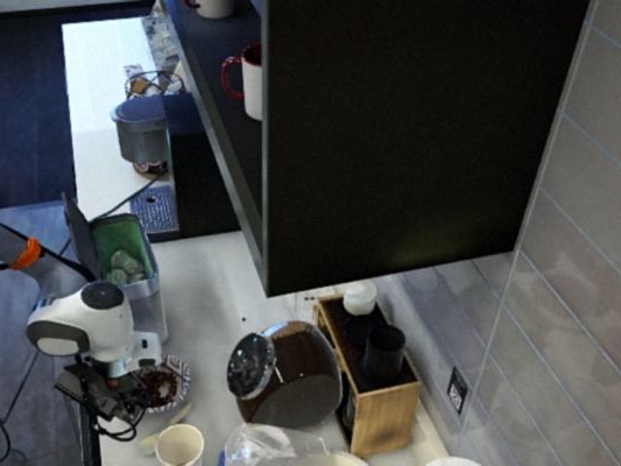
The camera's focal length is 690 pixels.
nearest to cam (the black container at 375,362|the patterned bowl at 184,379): The black container
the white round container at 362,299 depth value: 137 centimeters
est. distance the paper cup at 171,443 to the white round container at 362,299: 45 centimeters
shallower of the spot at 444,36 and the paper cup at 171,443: The spot at 444,36
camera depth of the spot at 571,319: 84 centimeters
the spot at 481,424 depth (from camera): 112 centimeters
